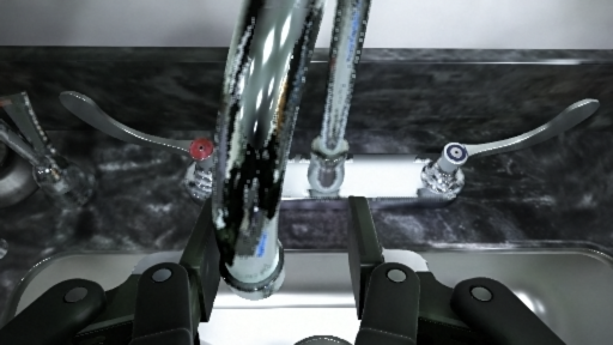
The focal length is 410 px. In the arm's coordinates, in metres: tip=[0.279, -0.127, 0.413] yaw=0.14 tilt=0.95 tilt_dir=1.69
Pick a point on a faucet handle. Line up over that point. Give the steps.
Faucet handle: pixel (90, 115)
Going straight down, the gripper lands at: (294, 325)
Offset right in the image ≈ -0.154 m
Offset up in the image ≈ 0.125 m
Image right, in the arm's axes = (cos(yaw), sin(yaw)) = (cos(0.14), sin(0.14)) = (0.990, 0.140)
Image up, in the arm's axes = (-sin(yaw), cos(yaw)) = (-0.140, 0.990)
Move = offset right × image right + offset up × image up = -0.154 × (0.990, 0.140) + 0.125 × (-0.140, 0.990) = (-0.170, 0.102) m
Target = tip + move = (0.279, -0.127) + (-0.170, 0.102) = (0.109, -0.025) m
Length of the move = √((-0.170)² + 0.102²) = 0.198 m
Lined up before moving (within 0.02 m)? 0.198 ≥ 0.02, so no
